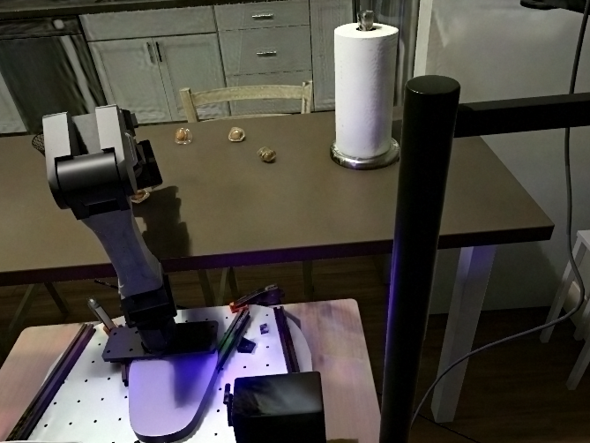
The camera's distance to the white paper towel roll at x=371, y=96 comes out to 103 cm.
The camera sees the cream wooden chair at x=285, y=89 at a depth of 156 cm.
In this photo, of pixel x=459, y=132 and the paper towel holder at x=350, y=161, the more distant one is the paper towel holder at x=350, y=161.
